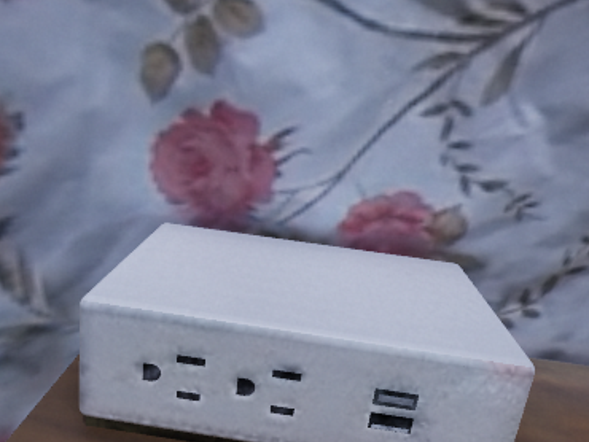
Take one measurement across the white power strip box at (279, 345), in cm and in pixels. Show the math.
Real span ≈ 13.7 cm
Edge pixels: (79, 314), (531, 385)
Span in the image = sqrt((531 - 79)^2 + (385 - 314)^2) = 458 px
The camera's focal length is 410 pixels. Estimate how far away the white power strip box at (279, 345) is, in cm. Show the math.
Distance = focal length * real span / span in the image = 410 * 13.7 / 458 = 12.3 cm
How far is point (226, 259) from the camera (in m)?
0.162
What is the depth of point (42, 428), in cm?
13.5
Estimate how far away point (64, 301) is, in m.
0.189
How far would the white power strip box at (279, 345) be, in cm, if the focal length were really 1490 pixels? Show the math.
Distance = focal length * real span / span in the image = 1490 * 13.7 / 458 = 44.6 cm
